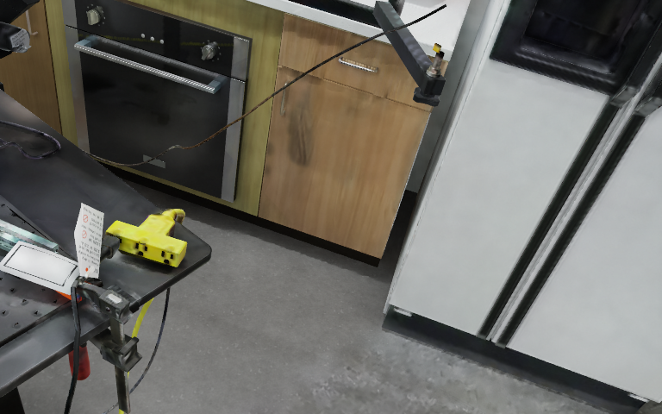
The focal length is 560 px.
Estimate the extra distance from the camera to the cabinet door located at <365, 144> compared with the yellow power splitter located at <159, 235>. by 0.86 metres
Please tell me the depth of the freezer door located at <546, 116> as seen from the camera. Approximately 1.25 metres.
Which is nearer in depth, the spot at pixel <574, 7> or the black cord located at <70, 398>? The black cord located at <70, 398> is nearer.
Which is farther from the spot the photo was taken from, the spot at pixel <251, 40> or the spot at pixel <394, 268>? The spot at pixel <394, 268> sits farther back.
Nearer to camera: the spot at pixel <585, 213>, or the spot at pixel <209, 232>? Should be the spot at pixel <585, 213>.
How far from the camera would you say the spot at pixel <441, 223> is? Looks like 1.49 metres.
